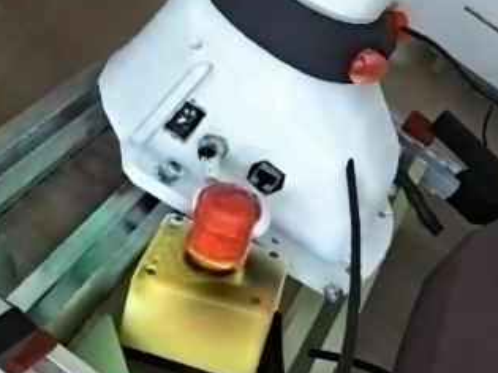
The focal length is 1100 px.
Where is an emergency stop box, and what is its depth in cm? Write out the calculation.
Pixel: (182, 278)
Edges: (129, 286), (282, 286)
Apparent size = 282 - 129 = 153 px
Actual size ≈ 8.4 cm
Depth = focal length · actual size / apparent size = 1100 · 8.4 / 153 = 60.4 cm
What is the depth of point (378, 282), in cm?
80.5
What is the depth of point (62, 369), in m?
0.54
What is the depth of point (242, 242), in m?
0.60
